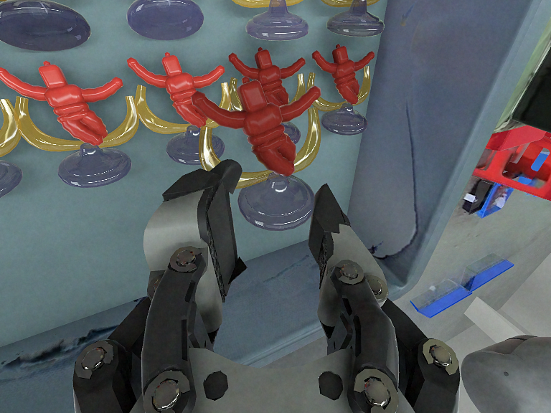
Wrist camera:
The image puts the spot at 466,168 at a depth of 19.0 cm.
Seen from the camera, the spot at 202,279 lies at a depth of 8.1 cm.
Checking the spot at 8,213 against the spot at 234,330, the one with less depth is the spot at 8,213.
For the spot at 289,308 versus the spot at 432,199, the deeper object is the spot at 289,308.
